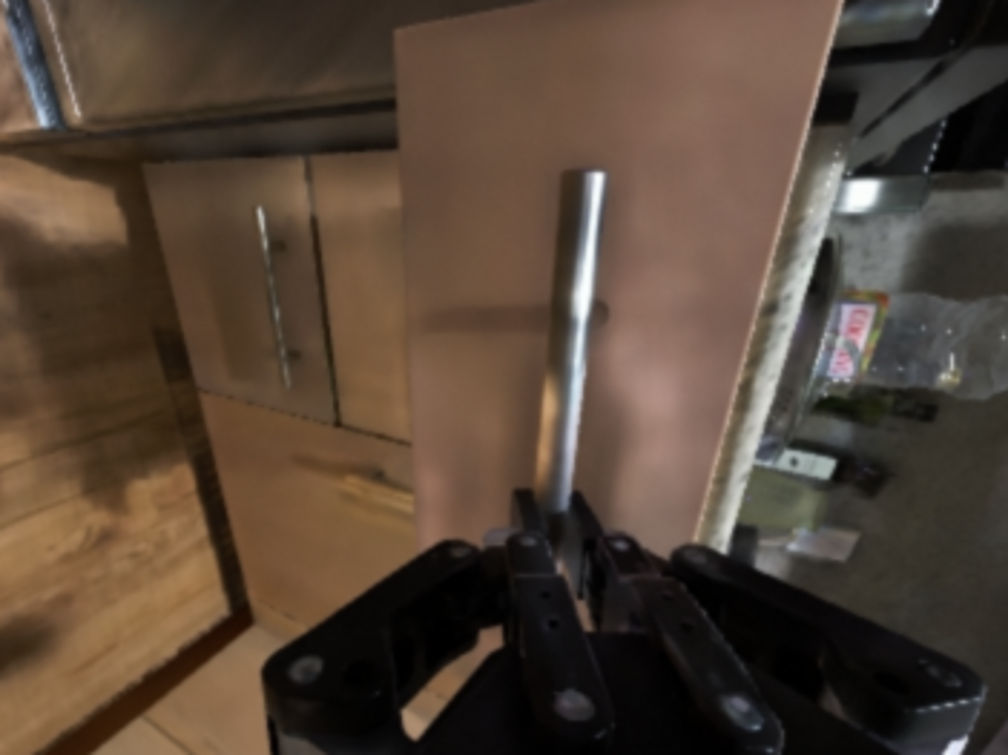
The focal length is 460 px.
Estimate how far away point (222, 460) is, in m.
0.75
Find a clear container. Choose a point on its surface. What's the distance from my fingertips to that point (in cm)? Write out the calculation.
Where the fingertips would meet: pixel (545, 515), depth ≈ 17.3 cm
Clear container: pixel (966, 360), depth ≈ 49.5 cm
Ahead = object depth − fingertip depth = 49.5 − 17.3 = 32.2 cm
Right of the fingertips ≈ 49.6 cm
Down from the fingertips ≈ -11.4 cm
Distance = √(ahead² + right² + down²) = √(32.2² + 49.6² + (-11.4)²) = 60.2 cm
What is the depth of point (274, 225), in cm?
51.8
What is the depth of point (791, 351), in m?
0.38
